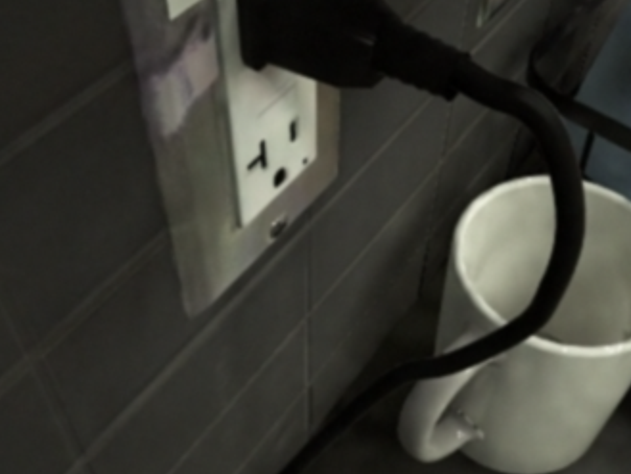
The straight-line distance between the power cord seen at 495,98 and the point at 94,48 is 0.073 metres.
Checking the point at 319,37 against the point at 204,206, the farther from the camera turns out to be the point at 204,206.
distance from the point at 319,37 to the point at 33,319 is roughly 0.080 metres
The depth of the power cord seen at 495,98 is 0.160 metres.
